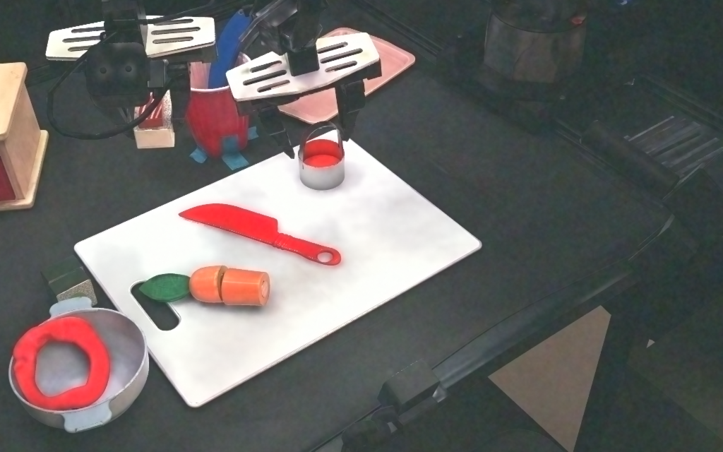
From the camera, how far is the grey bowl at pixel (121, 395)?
About 28.9 inches
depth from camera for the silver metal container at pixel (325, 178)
About 39.1 inches
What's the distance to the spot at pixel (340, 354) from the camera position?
About 32.6 inches
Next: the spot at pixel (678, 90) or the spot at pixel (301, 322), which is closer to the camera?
The spot at pixel (301, 322)
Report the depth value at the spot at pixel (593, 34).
About 45.4 inches
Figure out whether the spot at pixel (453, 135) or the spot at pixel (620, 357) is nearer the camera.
The spot at pixel (453, 135)
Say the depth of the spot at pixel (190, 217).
About 38.1 inches
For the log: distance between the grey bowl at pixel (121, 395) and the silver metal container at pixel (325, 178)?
About 14.4 inches
